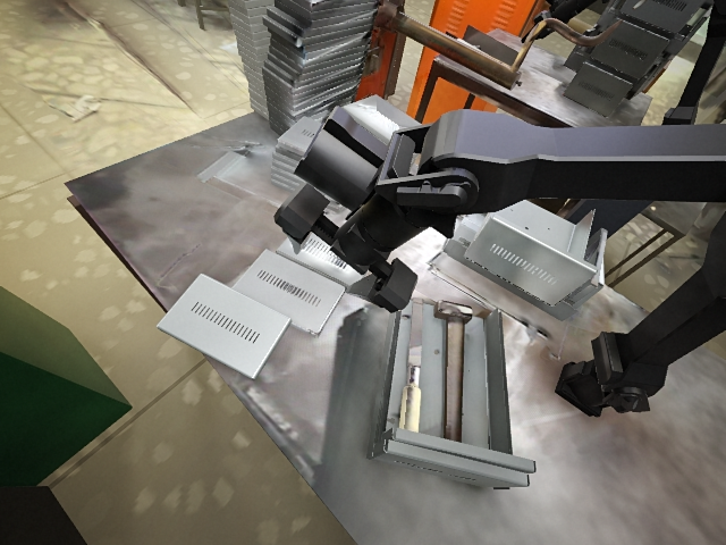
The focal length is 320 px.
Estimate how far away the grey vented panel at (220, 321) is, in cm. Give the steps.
True size: about 17.4 cm
Edge pixels: (179, 299), (274, 350)
Size in the image = sqrt((274 - 179)^2 + (350 - 299)^2) = 108 px
Distance from the camera = focal length * true size / size in the image = 320 * 17.4 / 108 = 51.6 cm
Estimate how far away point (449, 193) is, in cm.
22.1
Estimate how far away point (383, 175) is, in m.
0.24
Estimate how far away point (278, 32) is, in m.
0.59
